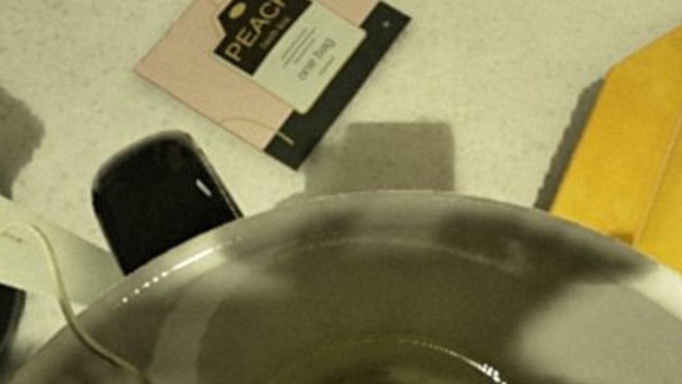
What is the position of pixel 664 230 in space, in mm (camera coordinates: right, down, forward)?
(126, 15, 186)

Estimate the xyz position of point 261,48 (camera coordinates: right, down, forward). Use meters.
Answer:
(-0.033, -0.061, 0.226)

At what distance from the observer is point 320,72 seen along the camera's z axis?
0.728ft

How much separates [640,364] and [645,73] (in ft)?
0.53

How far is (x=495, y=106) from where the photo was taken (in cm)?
21.5

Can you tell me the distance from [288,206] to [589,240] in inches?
1.17

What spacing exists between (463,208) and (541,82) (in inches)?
7.52

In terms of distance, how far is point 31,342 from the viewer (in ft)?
0.63

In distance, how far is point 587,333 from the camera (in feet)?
0.20

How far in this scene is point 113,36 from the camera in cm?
24.1

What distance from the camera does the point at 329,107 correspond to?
0.710 feet

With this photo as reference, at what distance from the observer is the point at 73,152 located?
0.22 metres

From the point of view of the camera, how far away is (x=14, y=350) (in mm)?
191

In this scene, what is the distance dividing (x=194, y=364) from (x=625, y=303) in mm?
55

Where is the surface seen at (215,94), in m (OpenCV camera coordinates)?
(-0.053, -0.040, 0.222)

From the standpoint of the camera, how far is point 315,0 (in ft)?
0.77
